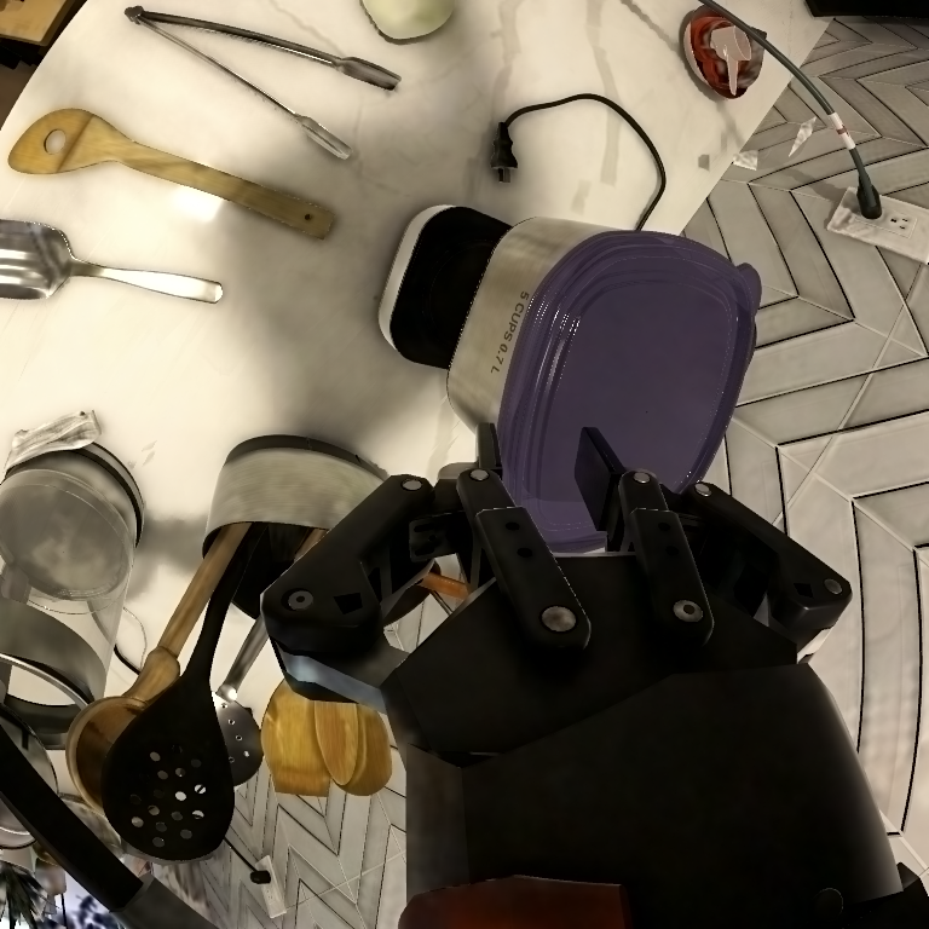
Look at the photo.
What side-to-side motion aligns the claw with the crumpled plastic bag at pixel (x=78, y=430)? (Unit: inches) A rough figure will do. Reply in plain English.
Measured sideways from the fingers, the position of the crumpled plastic bag at pixel (x=78, y=430) is 14 inches to the left.
What side-to-side motion aligns the claw with the point at (x=282, y=307)? (Unit: inches) A rough figure will do. Reply in plain English.
Measured sideways from the fingers, the position of the point at (x=282, y=307) is 7 inches to the left.
What side-to-side motion aligns the claw with the point at (x=899, y=277)? (Unit: inches) A rough figure will do. Reply in plain English.
Measured sideways from the fingers, the position of the point at (x=899, y=277) is 15 inches to the right.
